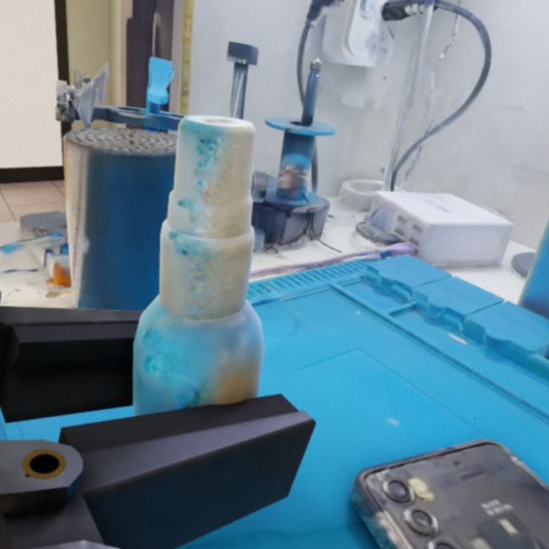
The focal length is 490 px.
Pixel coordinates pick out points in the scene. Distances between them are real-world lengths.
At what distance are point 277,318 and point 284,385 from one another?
0.064 metres

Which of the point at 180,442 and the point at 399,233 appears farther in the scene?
the point at 399,233

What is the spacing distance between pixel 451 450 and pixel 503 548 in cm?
4.2

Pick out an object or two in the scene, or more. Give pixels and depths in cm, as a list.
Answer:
- small white bottle (227, 361): 10.8 cm
- white usb charger (436, 242): 39.6 cm

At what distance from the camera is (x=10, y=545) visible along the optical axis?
64mm

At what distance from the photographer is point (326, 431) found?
213 mm

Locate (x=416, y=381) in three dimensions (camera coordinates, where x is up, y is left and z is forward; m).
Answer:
(-0.055, -0.072, 0.255)

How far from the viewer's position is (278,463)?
11.1cm

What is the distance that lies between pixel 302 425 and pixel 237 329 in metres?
0.026

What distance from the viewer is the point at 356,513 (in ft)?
0.580

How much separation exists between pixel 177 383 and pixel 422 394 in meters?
0.172

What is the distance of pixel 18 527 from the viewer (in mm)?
66

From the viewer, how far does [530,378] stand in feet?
0.892

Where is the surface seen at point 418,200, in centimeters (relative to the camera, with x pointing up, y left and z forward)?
(6.6, -12.8, 44.6)

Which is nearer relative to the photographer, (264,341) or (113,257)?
(113,257)

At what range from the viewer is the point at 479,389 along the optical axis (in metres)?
0.256

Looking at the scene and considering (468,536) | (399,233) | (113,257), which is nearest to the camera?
(468,536)

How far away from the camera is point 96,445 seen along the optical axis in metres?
0.086
